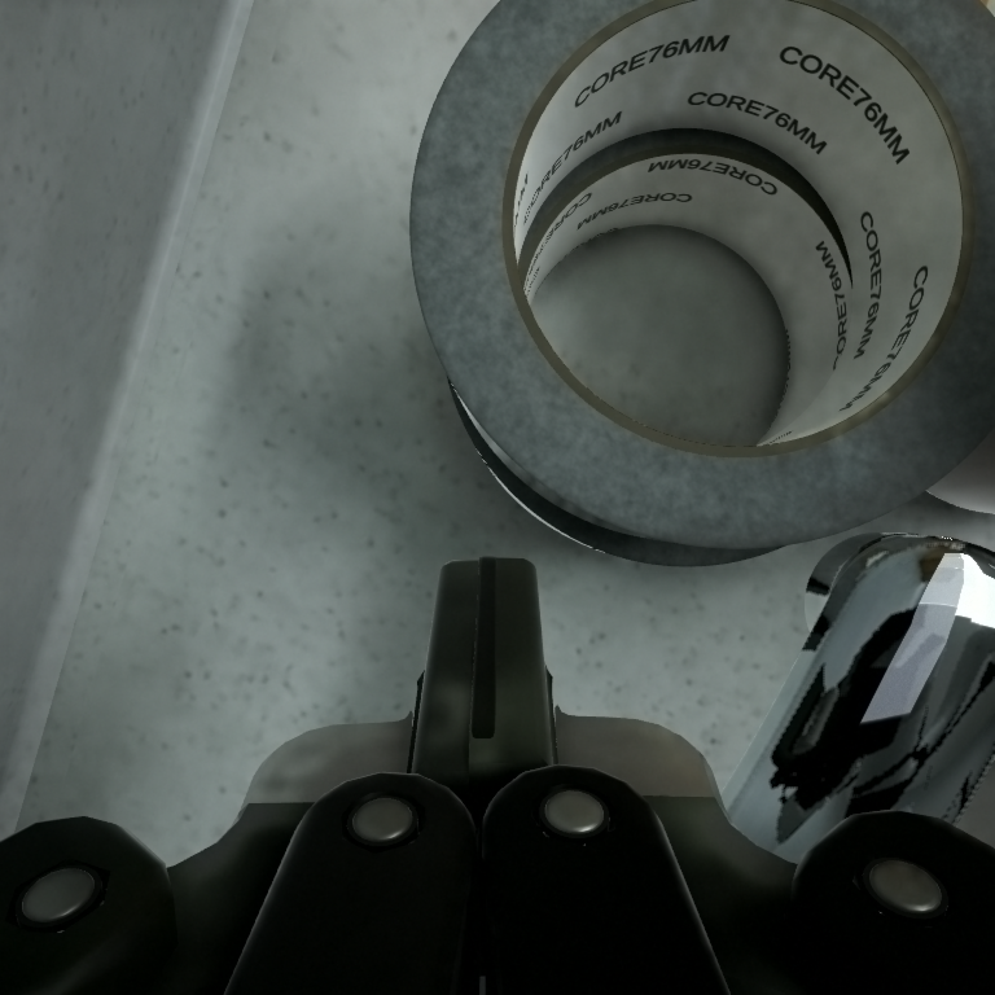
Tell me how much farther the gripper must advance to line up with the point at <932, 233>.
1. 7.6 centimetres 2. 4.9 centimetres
1
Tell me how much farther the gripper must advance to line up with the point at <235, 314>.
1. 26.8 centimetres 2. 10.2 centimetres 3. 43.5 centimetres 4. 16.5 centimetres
4
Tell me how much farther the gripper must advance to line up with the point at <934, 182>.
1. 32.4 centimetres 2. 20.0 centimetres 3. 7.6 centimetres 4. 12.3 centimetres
3
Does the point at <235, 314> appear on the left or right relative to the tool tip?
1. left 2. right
1
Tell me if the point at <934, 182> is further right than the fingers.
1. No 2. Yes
2
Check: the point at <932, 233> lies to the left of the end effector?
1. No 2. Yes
1
